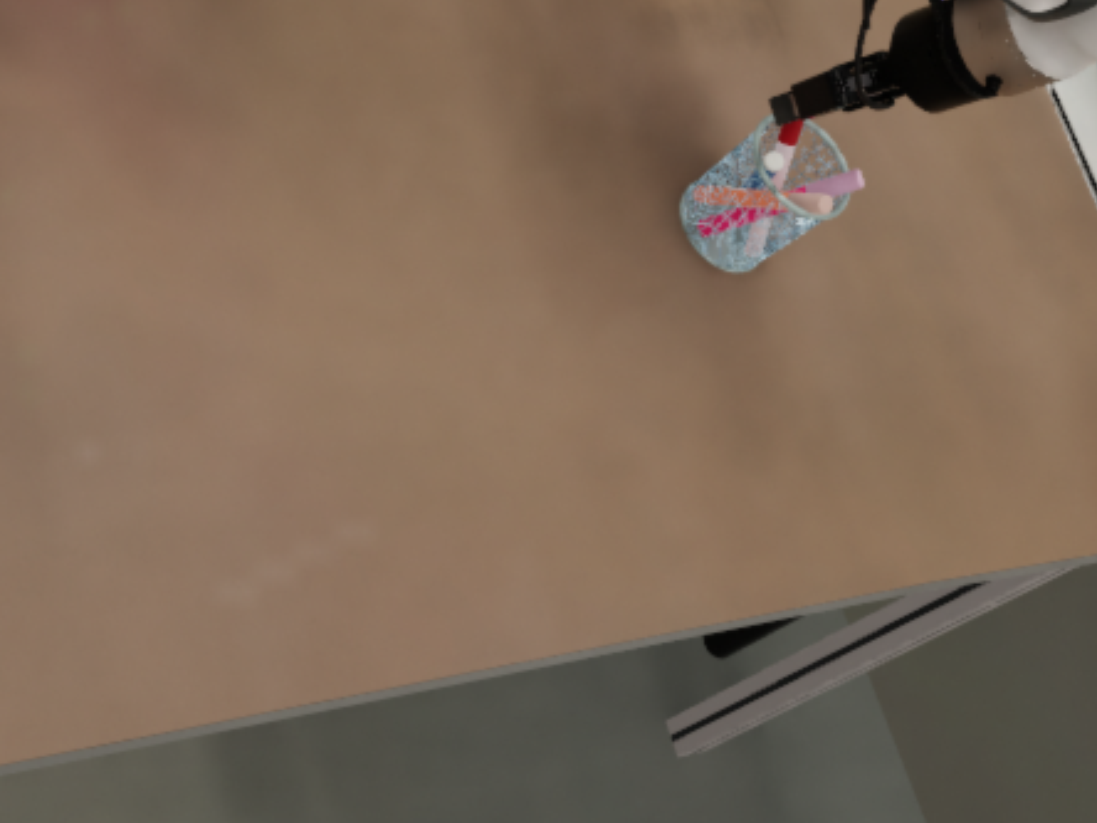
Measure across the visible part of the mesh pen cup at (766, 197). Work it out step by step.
Physical size ≈ 13.4 cm
Edge pixels: (701, 256), (832, 139)
Size in the image = √((832 - 701)² + (256 - 139)²) = 176 px
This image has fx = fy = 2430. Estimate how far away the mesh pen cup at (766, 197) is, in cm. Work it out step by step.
Depth = focal length · physical size / size in the image = 2430 · 13.4 / 176 = 185.0 cm
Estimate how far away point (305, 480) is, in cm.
158.0
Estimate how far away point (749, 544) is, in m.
1.757
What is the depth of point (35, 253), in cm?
155.3
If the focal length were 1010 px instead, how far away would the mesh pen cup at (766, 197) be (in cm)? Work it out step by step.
Depth = focal length · physical size / size in the image = 1010 · 13.4 / 176 = 76.9 cm
